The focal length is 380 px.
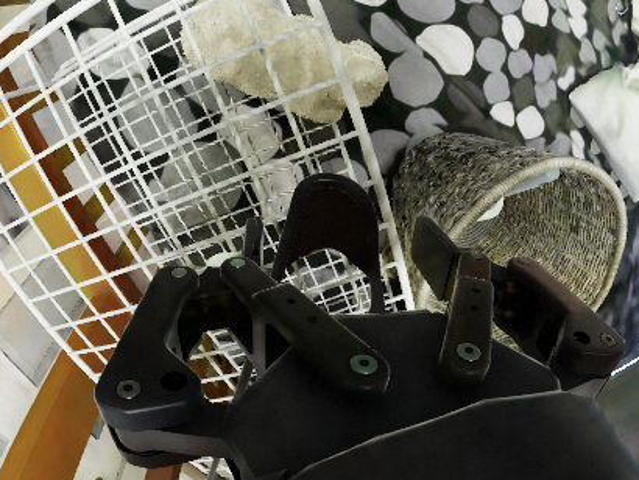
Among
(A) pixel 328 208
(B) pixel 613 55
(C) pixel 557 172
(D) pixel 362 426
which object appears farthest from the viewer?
(B) pixel 613 55

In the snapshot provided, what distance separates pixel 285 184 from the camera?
56.2cm

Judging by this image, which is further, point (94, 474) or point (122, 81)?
point (94, 474)

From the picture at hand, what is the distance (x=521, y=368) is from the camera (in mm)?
83

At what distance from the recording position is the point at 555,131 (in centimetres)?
54.3

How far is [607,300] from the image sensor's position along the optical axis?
806 millimetres

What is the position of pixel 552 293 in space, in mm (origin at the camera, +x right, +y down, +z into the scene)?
(77, 19, 108)

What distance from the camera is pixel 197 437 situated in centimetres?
6.9

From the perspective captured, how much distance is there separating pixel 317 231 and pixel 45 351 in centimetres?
137.5

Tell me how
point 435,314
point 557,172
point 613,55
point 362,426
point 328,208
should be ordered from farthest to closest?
point 613,55 > point 557,172 > point 328,208 > point 435,314 > point 362,426

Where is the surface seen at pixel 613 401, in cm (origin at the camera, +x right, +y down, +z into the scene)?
(106.4, 59.8, 98.4)

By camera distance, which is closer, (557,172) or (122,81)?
(557,172)

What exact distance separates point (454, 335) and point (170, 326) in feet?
0.231

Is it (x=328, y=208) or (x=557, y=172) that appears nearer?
(x=328, y=208)

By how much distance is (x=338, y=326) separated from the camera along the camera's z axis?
3.45 inches

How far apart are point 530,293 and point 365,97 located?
0.220 meters

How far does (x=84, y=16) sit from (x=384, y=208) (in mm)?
492

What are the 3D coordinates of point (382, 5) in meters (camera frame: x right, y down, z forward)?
(0.094, -0.303, 0.423)

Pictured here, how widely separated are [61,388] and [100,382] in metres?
0.405

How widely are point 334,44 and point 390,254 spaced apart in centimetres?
51.9

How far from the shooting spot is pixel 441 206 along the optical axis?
0.358 metres

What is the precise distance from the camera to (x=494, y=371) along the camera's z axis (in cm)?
8.3

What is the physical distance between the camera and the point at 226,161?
0.507m
